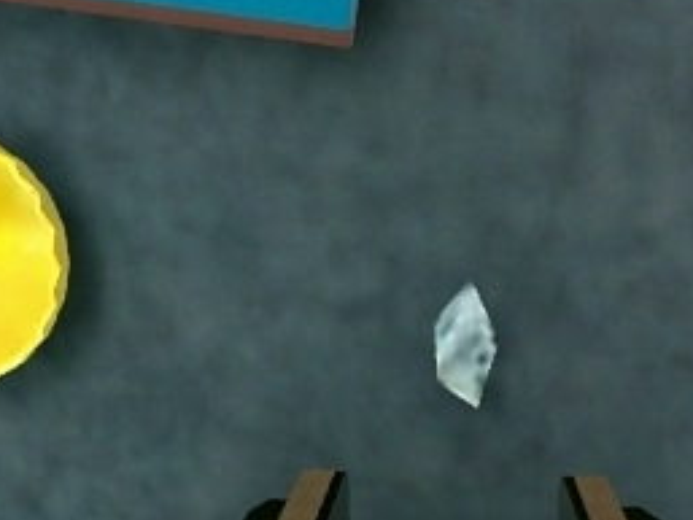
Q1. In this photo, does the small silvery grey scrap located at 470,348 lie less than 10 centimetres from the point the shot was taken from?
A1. No.

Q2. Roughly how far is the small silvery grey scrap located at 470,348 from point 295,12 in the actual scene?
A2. About 7.7 centimetres.

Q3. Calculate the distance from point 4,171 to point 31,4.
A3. About 3.5 centimetres.

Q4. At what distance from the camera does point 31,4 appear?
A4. About 21.3 centimetres.

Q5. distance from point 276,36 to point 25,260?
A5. About 7.4 centimetres.

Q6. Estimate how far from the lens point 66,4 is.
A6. About 20.8 centimetres.

